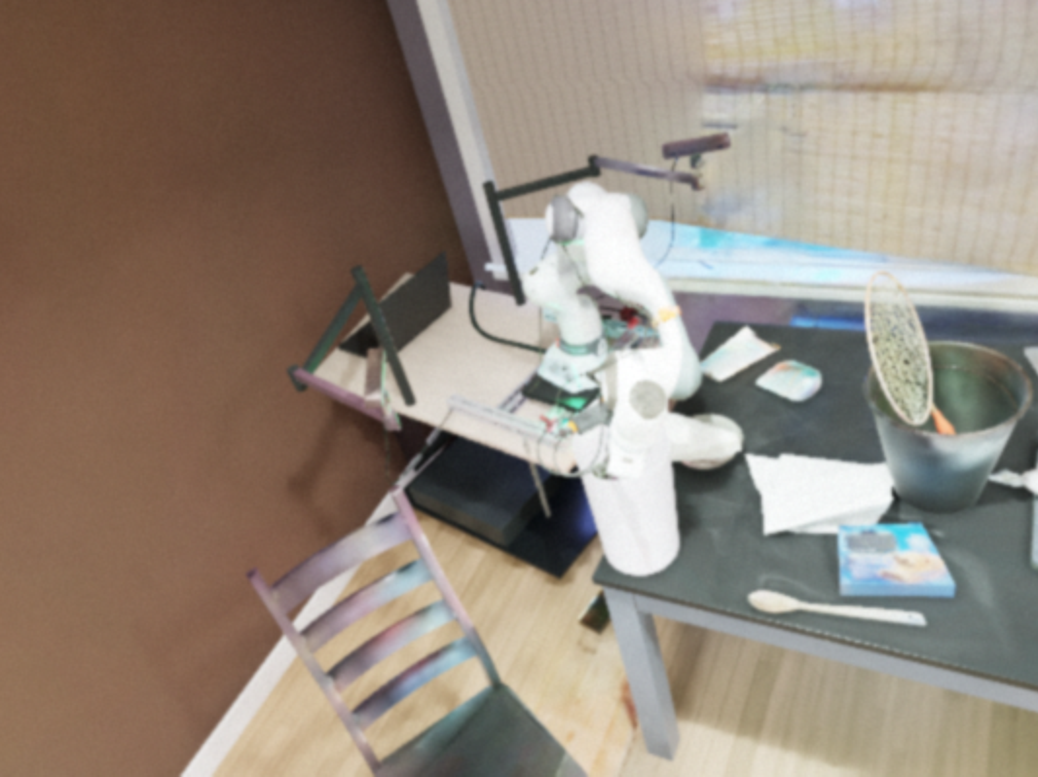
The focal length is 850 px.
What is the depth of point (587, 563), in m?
2.820
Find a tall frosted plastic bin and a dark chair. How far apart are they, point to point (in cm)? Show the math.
Tall frosted plastic bin: pixel (620, 524), depth ≈ 166.5 cm
Dark chair: pixel (509, 742), depth ≈ 190.4 cm
Gap across the image ≈ 57.1 cm
Depth gap = 190.4 − 166.5 = 23.9 cm
Distance = √(gap across the image² + depth gap²) = √(57.1² + 23.9²) = 61.9 cm
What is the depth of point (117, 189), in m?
2.091
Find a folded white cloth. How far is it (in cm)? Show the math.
Location: (826, 483)
Opposite edges: (761, 493), (891, 493)
Size in pixels = 891 − 761 = 130 px
Real size ≈ 26.1 cm
Distance from the camera = focal length × real size ÷ size in pixels = 850 × 26.1 ÷ 130 = 170.7 cm
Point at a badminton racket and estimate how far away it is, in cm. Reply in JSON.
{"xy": [941, 427], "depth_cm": 168.0}
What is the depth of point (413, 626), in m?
1.894
